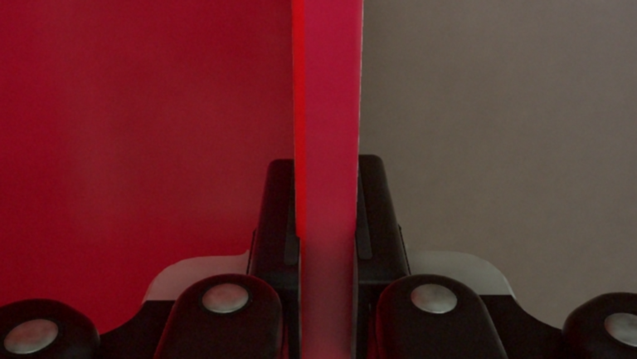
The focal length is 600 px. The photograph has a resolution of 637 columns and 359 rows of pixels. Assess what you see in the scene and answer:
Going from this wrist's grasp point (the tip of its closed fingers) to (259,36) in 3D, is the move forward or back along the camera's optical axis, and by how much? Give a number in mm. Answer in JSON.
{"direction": "forward", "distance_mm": 31}

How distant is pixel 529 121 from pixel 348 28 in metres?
0.133

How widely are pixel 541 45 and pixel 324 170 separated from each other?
0.124m

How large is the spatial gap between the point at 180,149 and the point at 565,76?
114mm

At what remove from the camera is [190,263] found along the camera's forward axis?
80mm

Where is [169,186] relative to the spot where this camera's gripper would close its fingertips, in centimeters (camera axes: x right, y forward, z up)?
(-4.0, 4.8, 0.3)

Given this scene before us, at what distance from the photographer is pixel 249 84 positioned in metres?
0.145

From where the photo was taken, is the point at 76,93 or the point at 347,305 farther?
the point at 76,93

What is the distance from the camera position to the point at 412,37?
0.174m

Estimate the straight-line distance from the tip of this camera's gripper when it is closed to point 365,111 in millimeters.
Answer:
80

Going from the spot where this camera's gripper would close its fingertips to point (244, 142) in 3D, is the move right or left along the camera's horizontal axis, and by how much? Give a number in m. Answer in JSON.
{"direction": "left", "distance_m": 0.020}

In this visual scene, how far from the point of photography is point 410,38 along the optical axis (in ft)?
0.571

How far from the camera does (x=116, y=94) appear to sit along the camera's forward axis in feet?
0.481

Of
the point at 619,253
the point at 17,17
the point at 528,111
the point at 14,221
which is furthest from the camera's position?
the point at 619,253

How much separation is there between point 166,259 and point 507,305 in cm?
11.7

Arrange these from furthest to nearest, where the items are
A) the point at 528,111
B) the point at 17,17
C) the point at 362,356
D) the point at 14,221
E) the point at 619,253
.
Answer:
the point at 619,253, the point at 528,111, the point at 14,221, the point at 17,17, the point at 362,356

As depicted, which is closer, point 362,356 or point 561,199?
point 362,356

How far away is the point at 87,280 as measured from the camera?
0.171 meters

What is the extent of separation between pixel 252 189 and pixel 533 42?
0.092 m

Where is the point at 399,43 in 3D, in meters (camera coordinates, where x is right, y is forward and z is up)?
(0.023, 0.175, 0.039)

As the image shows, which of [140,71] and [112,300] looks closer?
[140,71]

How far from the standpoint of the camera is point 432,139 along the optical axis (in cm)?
18.8

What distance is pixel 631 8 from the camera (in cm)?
17.0

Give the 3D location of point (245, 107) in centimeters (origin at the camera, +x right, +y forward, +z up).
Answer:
(-1.8, 14.8, 1.8)

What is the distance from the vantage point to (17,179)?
15.7cm

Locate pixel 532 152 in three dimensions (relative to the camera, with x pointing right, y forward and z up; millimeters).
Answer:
(68, 190, 9)

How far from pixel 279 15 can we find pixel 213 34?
0.053 ft
